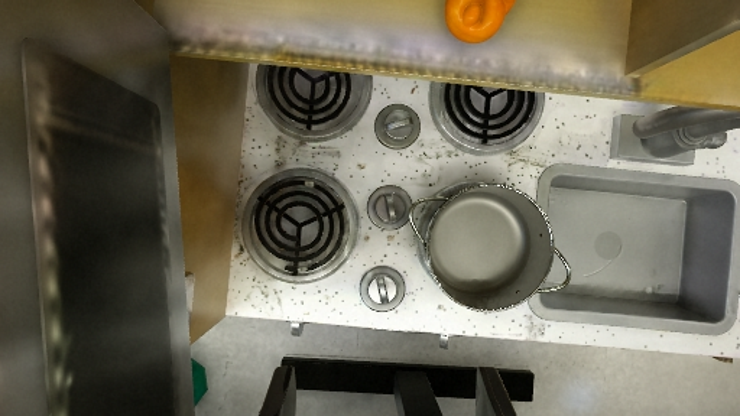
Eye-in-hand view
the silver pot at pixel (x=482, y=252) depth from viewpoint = 521 millimeters
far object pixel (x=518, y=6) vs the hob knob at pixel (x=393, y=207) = the hob knob at pixel (x=393, y=207)
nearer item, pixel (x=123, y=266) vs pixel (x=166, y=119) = pixel (x=123, y=266)
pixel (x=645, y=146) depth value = 520 millimeters
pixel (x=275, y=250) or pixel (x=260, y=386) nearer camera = pixel (x=275, y=250)
